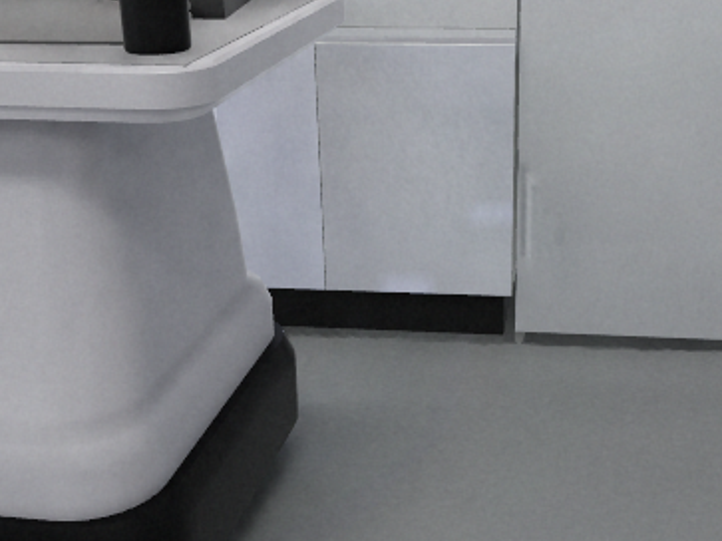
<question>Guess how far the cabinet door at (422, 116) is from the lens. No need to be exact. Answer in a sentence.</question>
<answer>The cabinet door at (422, 116) appears at a camera distance of 218 cm.</answer>
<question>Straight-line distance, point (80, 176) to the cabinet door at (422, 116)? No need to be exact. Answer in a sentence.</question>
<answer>Point (80, 176) and the cabinet door at (422, 116) are 93 cm apart.</answer>
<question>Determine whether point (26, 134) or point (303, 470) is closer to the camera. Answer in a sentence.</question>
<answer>Of point (26, 134) and point (303, 470), the lower depth value goes to point (26, 134).</answer>
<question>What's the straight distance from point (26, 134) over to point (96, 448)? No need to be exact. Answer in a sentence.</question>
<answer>In the real scene, point (26, 134) and point (96, 448) are separated by 37 cm, point to point.</answer>
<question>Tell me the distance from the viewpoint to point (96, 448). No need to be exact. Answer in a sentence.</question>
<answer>Judging by eye, point (96, 448) is 138 cm from the camera.</answer>
